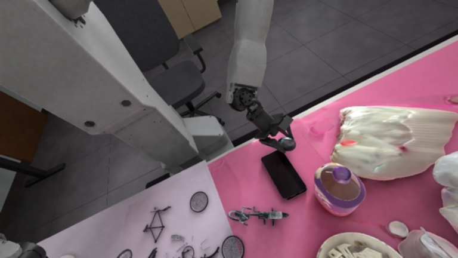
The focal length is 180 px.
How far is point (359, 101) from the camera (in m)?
0.66
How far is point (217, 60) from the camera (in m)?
2.30
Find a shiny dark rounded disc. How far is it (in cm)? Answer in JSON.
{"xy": [288, 147], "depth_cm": 58.9}
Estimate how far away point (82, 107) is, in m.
0.48
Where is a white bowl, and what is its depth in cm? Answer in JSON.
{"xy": [338, 239], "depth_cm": 45.5}
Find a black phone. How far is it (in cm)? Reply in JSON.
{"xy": [278, 159], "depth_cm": 62.2}
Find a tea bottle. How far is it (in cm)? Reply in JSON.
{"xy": [335, 199], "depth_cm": 40.6}
